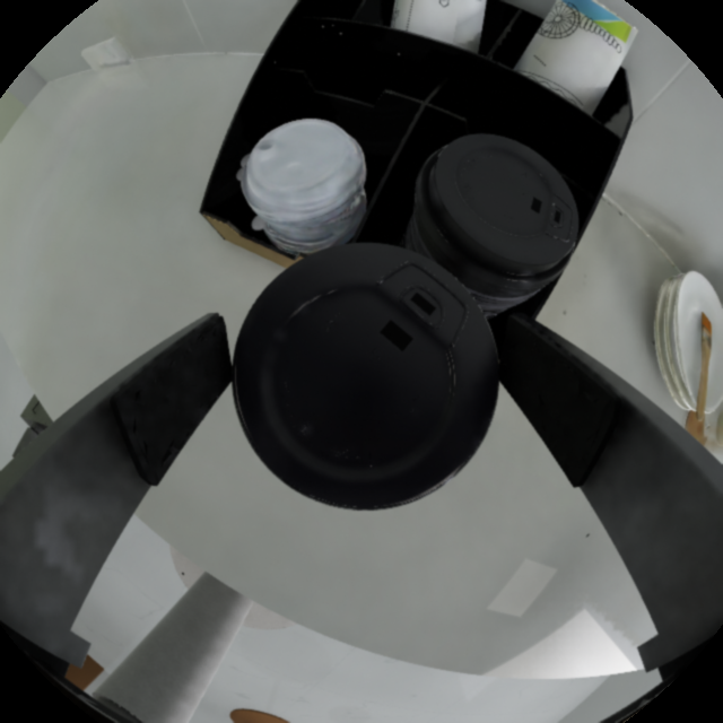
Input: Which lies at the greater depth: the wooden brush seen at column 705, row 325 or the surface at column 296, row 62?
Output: The wooden brush seen at column 705, row 325
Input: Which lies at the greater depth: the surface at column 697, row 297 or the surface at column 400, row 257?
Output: The surface at column 697, row 297
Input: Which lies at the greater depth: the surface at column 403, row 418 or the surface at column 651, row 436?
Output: The surface at column 403, row 418
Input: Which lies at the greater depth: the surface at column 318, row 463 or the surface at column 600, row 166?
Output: The surface at column 600, row 166
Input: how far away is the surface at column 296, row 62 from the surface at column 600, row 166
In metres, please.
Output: Roughly 0.248 metres
